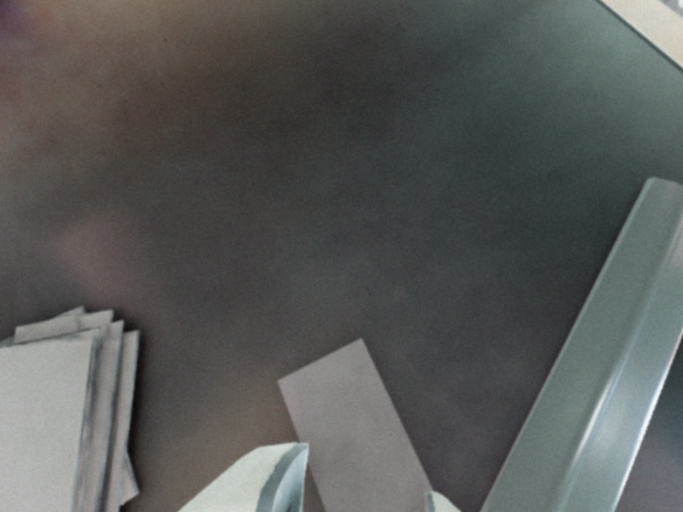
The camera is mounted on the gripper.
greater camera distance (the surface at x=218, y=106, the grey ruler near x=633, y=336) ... the surface at x=218, y=106
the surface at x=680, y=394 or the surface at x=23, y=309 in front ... the surface at x=680, y=394
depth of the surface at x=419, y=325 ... 12cm
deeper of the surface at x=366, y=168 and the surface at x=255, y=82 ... the surface at x=255, y=82
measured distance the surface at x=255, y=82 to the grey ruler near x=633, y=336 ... 23cm
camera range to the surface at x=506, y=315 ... 12cm
